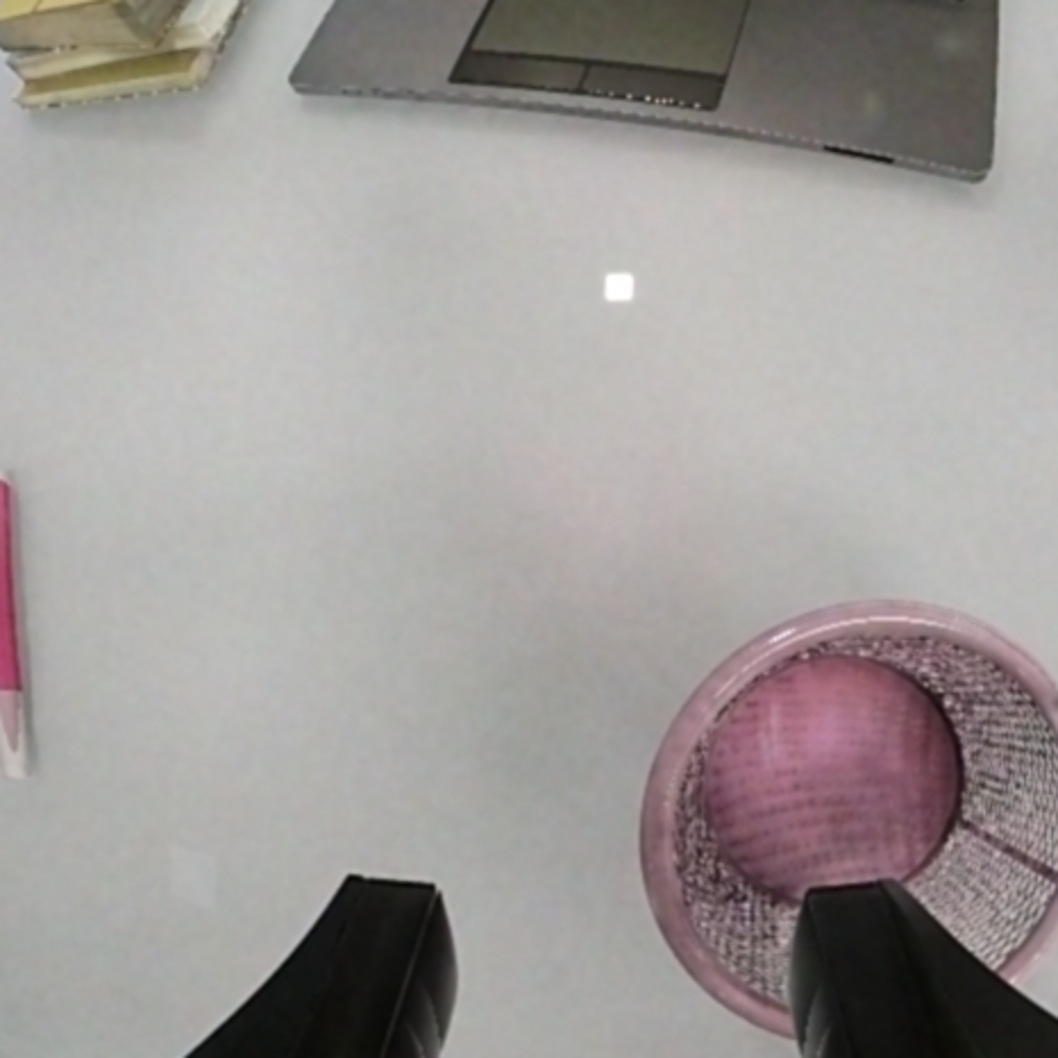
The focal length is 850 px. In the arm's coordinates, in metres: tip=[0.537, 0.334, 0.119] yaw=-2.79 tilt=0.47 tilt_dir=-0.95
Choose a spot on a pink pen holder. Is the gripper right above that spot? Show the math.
Pink pen holder: at (757, 788)
Going straight down, the gripper lands at: (656, 878)
Gap right in the image ≈ 0.018 m
Gap up in the image ≈ 0.006 m
Image right, in the arm's axes = (cos(yaw), sin(yaw)) = (cos(-2.79), sin(-2.79)) = (-0.939, -0.344)
Image up, in the arm's axes = (-sin(yaw), cos(yaw)) = (0.344, -0.939)
Move = gap right · image right + gap up · image up = 0.018 · (-0.939, -0.344) + 0.006 · (0.344, -0.939) = (-0.015, -0.012) m
New position = tip + move = (0.537, 0.334) + (-0.015, -0.012) = (0.522, 0.322) m
Length of the move = √((-0.015)² + (-0.012)²) = 0.019 m
Lined up (within 0.02 m)? 0.019 < 0.02, so yes
